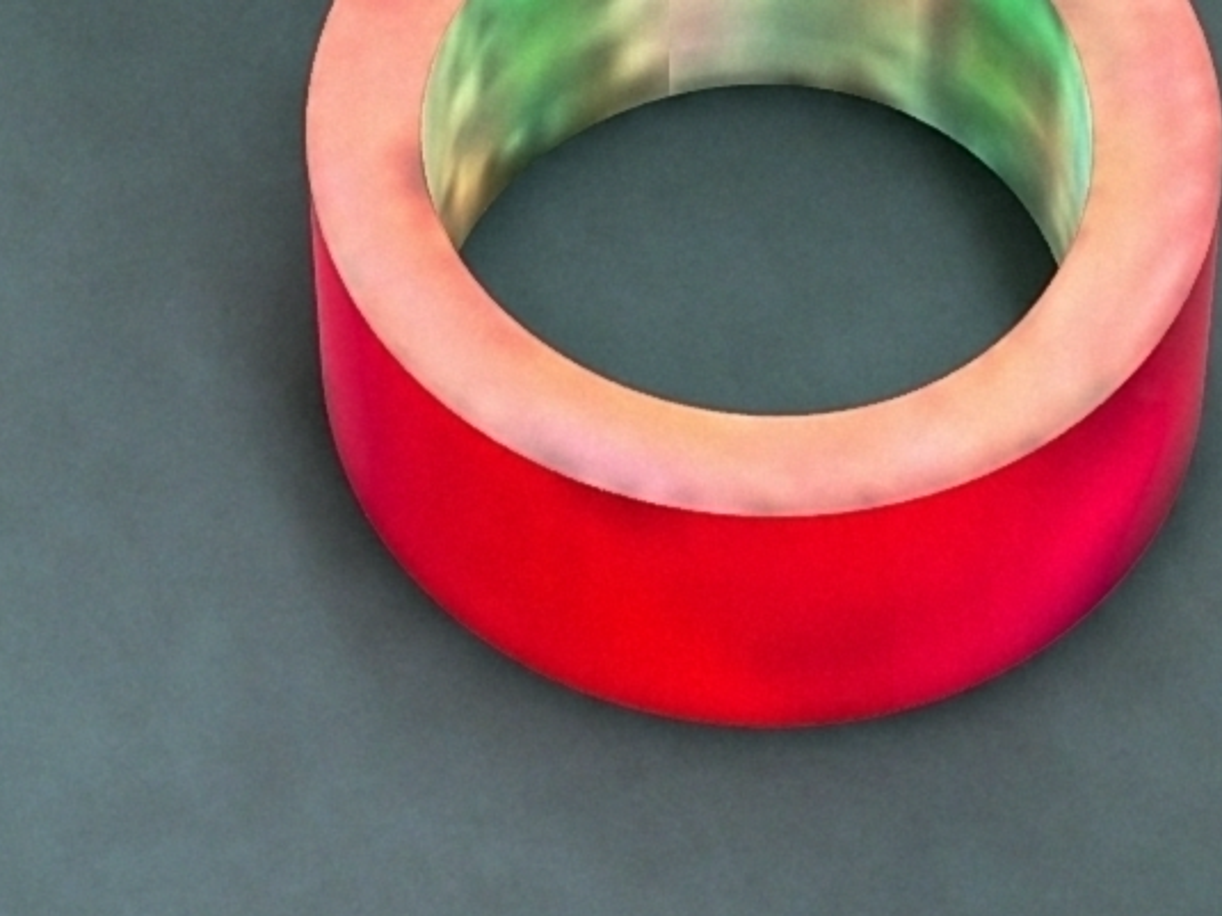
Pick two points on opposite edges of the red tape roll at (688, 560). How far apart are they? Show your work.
True size ~ 9.8 cm
Opposite edges: (322, 363), (1206, 363)
Apparent size = 1206 - 322 = 884 px
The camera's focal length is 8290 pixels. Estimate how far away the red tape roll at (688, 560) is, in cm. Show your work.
Distance = focal length * true size / apparent size = 8290 * 9.8 / 884 = 91.9 cm
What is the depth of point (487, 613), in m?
0.929
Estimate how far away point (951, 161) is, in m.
0.970
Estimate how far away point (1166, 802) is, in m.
0.926
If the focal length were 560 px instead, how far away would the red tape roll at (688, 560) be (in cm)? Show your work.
Distance = focal length * true size / apparent size = 560 * 9.8 / 884 = 6.2 cm
